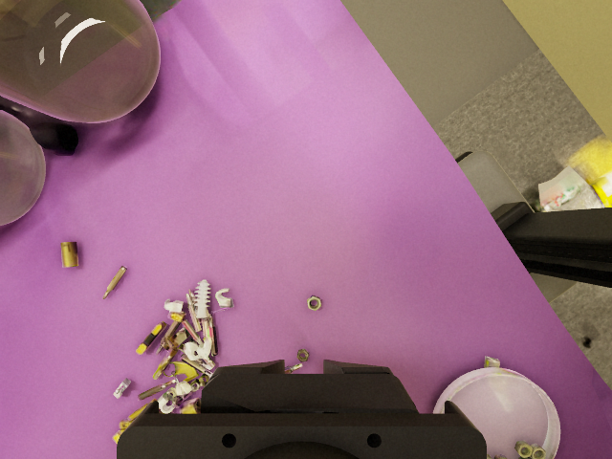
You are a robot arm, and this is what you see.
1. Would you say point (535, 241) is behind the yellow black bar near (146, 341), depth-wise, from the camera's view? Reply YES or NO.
YES
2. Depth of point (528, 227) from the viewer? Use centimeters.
69.4 centimeters
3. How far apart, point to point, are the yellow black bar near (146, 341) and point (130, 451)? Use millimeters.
164 millimeters
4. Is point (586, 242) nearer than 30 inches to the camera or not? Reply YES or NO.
YES
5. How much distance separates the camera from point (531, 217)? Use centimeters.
72.8 centimeters
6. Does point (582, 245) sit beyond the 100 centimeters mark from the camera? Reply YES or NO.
NO
